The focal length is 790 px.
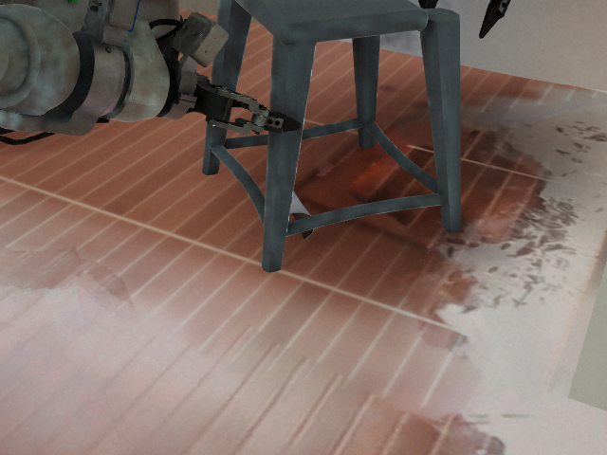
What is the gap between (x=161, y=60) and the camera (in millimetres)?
767

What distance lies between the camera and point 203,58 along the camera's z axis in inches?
30.88

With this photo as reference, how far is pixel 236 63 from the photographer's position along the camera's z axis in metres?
1.068

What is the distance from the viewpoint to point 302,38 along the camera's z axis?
850 millimetres

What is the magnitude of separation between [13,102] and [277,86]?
0.997 ft

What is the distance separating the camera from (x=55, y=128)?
2.368 feet

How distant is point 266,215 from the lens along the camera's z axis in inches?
37.38

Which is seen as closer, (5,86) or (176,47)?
(5,86)

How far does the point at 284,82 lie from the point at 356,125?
36.8cm

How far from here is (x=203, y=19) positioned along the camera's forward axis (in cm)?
78.2

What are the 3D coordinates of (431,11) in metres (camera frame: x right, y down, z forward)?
(0.151, -0.255, 0.938)

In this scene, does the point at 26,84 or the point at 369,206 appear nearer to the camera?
the point at 26,84

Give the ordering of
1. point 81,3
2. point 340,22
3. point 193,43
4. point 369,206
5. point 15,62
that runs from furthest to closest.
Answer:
point 81,3, point 369,206, point 340,22, point 193,43, point 15,62

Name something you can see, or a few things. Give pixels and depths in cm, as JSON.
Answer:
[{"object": "blue-grey stool", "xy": [357, 24], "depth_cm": 86.7}]

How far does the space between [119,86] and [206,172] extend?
0.451m

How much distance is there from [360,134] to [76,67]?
62.2 cm

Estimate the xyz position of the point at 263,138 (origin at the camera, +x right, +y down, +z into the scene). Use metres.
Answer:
(-0.059, -0.130, 1.168)

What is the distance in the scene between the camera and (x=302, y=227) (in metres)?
0.973
